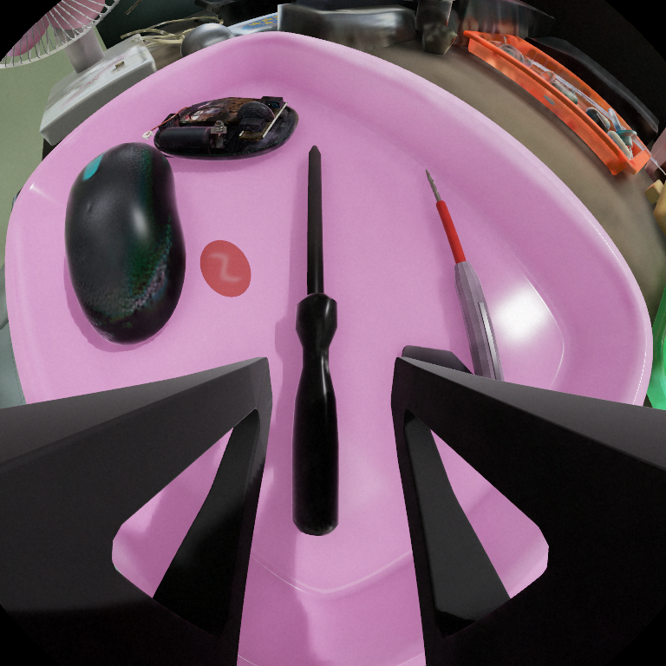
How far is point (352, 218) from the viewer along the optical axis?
0.121 meters

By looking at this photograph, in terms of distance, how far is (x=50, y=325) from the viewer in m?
0.088

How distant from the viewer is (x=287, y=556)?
0.087 metres

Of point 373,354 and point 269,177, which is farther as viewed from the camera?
point 269,177

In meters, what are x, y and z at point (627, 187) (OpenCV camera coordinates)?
(0.264, -0.130, 0.147)

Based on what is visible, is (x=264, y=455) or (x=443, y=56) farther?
(x=443, y=56)

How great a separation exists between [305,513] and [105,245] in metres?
0.112

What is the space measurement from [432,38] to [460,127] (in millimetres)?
184

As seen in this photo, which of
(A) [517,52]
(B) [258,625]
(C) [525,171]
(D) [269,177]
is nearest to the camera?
(B) [258,625]

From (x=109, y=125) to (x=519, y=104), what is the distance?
1.012 ft

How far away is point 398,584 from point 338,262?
127 mm

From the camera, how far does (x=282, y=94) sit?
0.148m

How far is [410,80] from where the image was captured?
0.346 ft

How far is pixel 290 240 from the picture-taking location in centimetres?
11.8

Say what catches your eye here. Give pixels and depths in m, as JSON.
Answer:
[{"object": "black computer mouse", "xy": [115, 291], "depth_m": 0.085}, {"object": "black handled screwdriver", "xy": [310, 501], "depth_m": 0.080}]

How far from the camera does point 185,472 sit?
0.310 feet

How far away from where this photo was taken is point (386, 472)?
9.6 centimetres

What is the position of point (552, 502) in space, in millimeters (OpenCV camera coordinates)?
(18, 14, 17)
